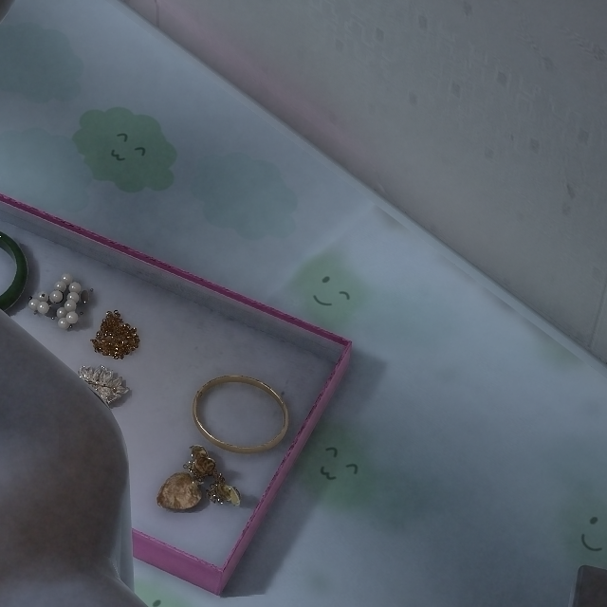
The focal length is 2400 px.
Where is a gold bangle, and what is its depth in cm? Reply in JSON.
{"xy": [251, 450], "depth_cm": 157.1}
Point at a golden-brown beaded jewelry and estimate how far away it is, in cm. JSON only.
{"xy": [111, 319], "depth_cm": 163.3}
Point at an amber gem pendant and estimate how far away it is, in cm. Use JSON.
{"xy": [189, 495], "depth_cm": 154.7}
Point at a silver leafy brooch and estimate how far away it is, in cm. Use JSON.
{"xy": [82, 373], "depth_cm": 160.8}
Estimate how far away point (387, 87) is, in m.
1.60
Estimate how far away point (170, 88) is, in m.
1.75
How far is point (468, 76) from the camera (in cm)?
152.3
